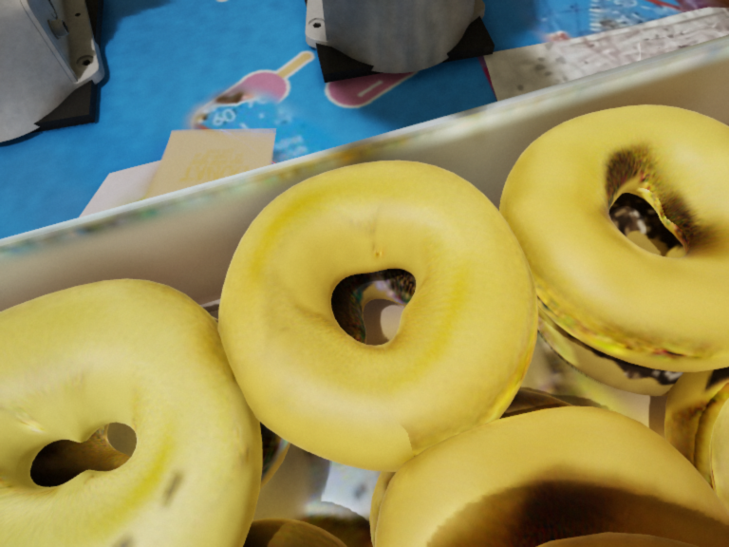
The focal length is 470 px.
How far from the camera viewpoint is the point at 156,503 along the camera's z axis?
0.09 metres

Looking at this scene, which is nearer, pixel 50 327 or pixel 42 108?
pixel 50 327

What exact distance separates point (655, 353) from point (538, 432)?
0.123 feet

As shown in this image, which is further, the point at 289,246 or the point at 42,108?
the point at 42,108

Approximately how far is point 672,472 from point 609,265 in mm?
45

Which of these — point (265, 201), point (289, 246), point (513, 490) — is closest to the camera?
point (513, 490)

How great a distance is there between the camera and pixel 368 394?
0.10 metres

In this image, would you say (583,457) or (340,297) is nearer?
(583,457)

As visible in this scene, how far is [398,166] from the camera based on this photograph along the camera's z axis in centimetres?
12.6

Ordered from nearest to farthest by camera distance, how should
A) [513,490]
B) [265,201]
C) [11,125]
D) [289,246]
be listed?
1. [513,490]
2. [289,246]
3. [265,201]
4. [11,125]

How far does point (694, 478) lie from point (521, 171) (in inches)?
3.13

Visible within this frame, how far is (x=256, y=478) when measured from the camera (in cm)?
10.4

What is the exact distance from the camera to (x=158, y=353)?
0.346 feet

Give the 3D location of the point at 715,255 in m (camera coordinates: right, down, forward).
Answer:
(0.086, -0.004, 0.116)

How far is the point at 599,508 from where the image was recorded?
8.7cm

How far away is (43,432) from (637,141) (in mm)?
162

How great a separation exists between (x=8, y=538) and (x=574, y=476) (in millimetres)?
108

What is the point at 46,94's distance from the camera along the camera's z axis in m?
0.43

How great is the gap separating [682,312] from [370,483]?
0.311 ft

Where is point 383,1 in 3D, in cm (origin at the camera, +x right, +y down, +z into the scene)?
(1.6, -23.4, 40.7)

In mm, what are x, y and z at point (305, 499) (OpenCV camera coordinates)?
(-18, 67, 140)

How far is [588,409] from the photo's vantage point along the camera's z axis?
0.10 metres

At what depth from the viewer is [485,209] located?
0.388ft
